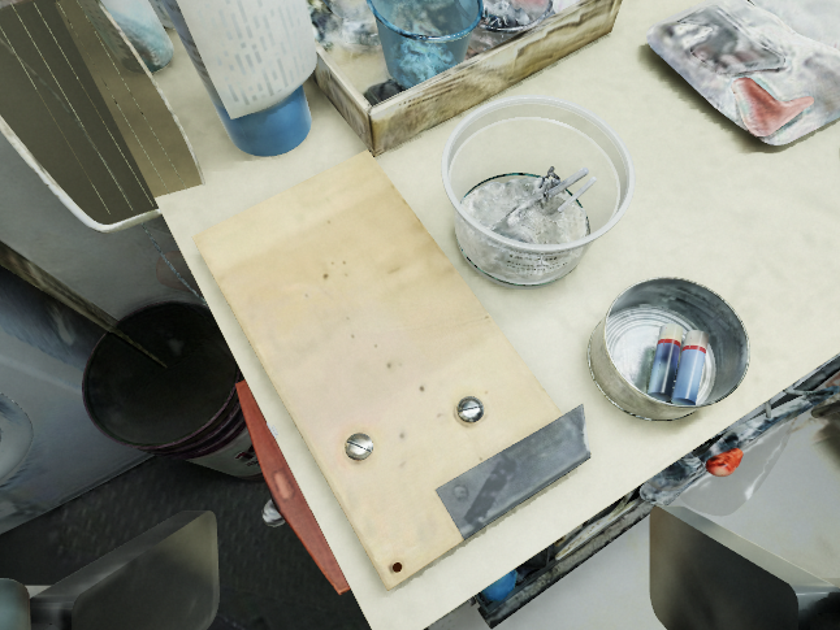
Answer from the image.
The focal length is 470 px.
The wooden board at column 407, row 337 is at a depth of 29.7 centimeters.
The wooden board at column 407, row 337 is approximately 13.7 centimeters in width.
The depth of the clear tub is 35.3 centimeters.
